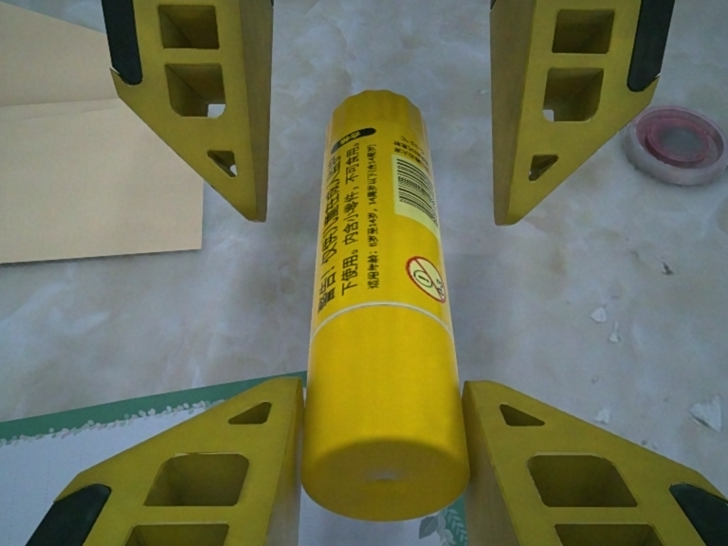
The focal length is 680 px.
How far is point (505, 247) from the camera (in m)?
0.318
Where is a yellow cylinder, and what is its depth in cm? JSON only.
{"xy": [411, 434], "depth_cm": 9.2}
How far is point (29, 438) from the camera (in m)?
0.261
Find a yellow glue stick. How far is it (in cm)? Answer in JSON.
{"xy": [386, 223], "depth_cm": 12.4}
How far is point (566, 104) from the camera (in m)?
0.155
